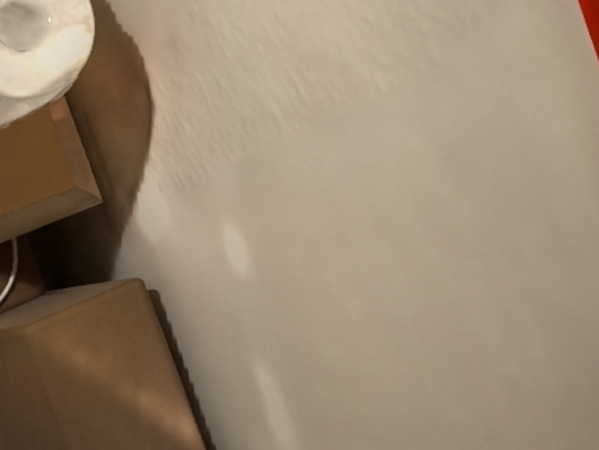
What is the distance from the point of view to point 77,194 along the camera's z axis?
1121 mm

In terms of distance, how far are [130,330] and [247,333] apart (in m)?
0.13

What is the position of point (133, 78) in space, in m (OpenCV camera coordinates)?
(-0.147, -0.130, 1.004)

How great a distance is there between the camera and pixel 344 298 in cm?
83.9

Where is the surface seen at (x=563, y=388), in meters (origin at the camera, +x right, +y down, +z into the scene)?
(0.147, 0.092, 0.675)

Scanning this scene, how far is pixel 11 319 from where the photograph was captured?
109.2 centimetres

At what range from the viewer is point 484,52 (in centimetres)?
62.5

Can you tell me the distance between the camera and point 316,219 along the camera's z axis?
0.83 metres

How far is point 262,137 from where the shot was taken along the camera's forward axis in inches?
33.54

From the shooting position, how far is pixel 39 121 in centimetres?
110.4

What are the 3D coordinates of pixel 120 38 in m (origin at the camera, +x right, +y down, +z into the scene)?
(-0.157, -0.165, 0.995)

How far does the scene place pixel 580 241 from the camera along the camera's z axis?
620 mm

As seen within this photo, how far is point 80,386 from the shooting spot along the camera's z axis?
3.425 feet

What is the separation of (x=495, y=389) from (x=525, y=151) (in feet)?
0.57
